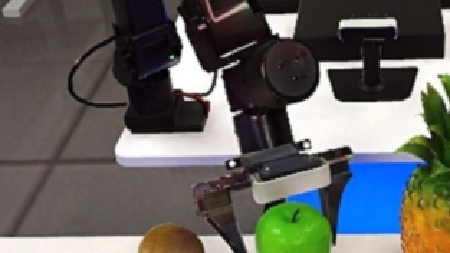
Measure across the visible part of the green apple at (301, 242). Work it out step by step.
Real size: about 7.8 cm
Endpoints: (254, 242), (332, 242)
Size in the image = 332 - 254 = 78 px
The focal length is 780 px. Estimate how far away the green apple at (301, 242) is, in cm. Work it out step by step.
Distance from the camera = focal length * real size / size in the image = 780 * 7.8 / 78 = 78.0 cm
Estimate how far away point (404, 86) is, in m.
1.115
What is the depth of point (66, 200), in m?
2.131
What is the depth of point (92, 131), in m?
2.414
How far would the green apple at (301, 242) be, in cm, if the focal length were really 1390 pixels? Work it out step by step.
Distance from the camera = focal length * real size / size in the image = 1390 * 7.8 / 78 = 139.0 cm
